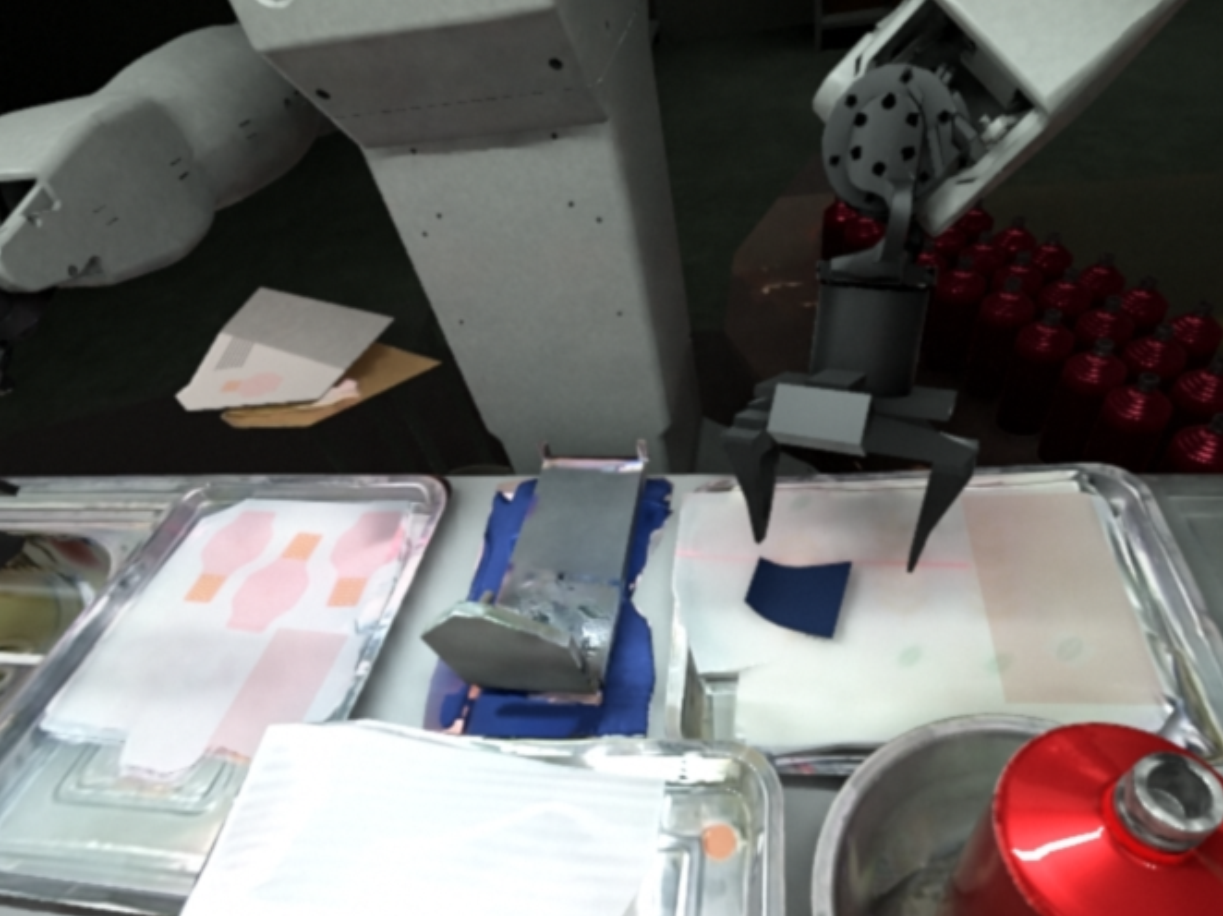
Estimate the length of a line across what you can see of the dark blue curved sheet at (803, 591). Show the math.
Real span: about 6.4 cm
Edges: (751, 578), (842, 601)
Apparent span = sqrt((842 - 751)^2 + (601 - 578)^2) = 94 px
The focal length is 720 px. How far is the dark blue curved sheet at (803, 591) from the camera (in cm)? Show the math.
Distance = focal length * real span / apparent span = 720 * 6.4 / 94 = 49.0 cm
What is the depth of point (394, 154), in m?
0.497
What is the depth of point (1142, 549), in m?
0.512
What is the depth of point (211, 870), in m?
0.385
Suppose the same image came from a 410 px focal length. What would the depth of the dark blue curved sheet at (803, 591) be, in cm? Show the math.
Distance = focal length * real span / apparent span = 410 * 6.4 / 94 = 27.9 cm
